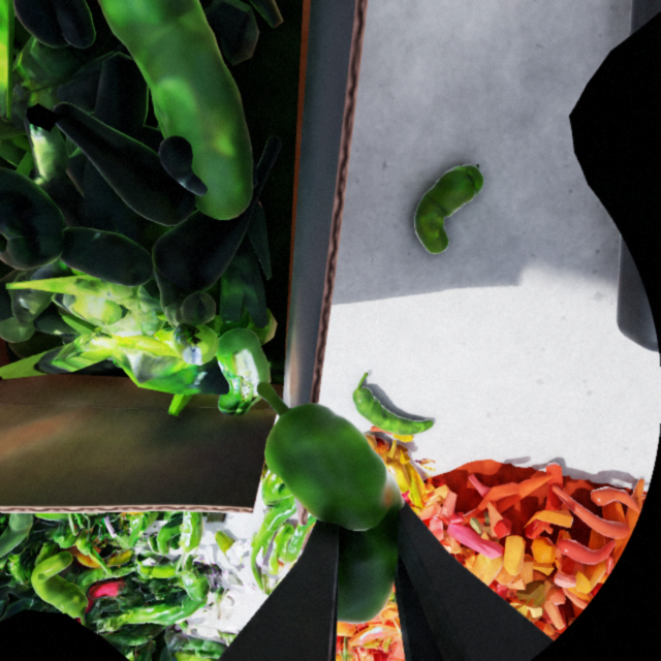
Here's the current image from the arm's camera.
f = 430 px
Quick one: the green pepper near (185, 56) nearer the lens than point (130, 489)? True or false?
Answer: True
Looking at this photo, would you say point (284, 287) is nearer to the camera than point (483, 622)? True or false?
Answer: False
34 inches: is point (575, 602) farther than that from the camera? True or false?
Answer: False
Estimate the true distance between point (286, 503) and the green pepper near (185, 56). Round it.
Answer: 20 inches
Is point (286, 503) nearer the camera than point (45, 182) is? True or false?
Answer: False
